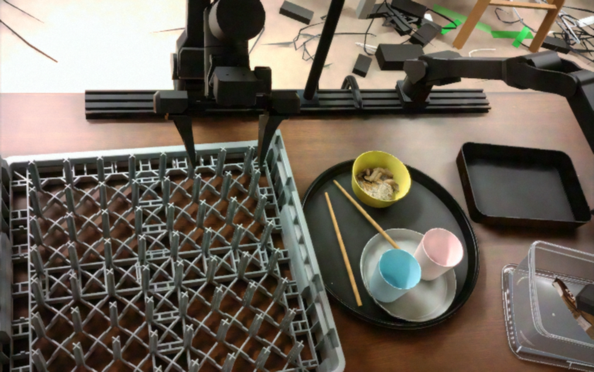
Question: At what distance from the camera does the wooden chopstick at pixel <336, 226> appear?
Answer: 112.6cm

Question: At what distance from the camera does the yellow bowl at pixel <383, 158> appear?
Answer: 120.8cm

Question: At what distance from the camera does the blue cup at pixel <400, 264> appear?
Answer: 106.0cm

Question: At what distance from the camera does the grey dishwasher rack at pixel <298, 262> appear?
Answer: 102.0cm

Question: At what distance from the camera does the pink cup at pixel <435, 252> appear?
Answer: 112.3cm

